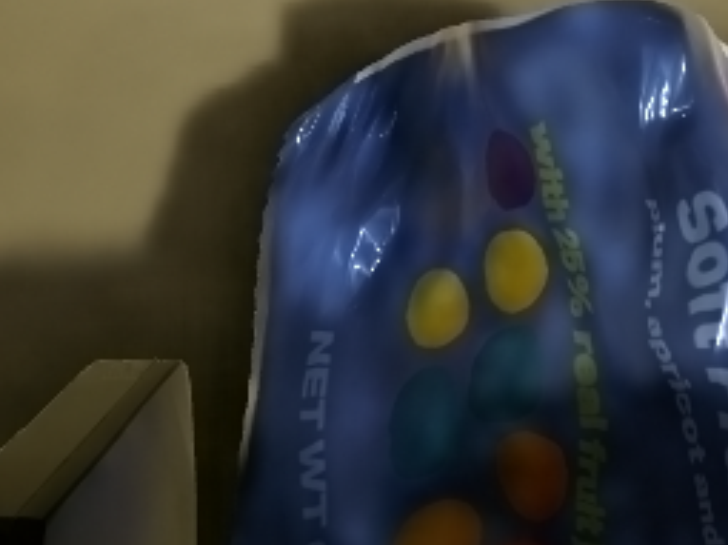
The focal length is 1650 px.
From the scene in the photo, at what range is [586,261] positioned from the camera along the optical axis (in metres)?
0.118

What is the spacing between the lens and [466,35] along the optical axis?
12.4 cm

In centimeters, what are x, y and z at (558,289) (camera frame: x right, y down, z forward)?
(1.4, 0.1, 12.0)

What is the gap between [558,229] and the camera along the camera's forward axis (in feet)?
0.392

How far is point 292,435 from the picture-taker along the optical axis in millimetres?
128

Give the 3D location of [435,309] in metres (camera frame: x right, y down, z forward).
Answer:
(0.006, 0.003, 0.127)

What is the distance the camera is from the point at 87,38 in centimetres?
14.6

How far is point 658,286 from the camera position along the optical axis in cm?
11.6

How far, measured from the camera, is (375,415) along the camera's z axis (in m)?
0.126

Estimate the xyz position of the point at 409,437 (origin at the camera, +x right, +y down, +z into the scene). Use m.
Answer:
(0.004, 0.012, 0.124)

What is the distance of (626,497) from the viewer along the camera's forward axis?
4.67 inches

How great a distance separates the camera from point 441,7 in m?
0.144
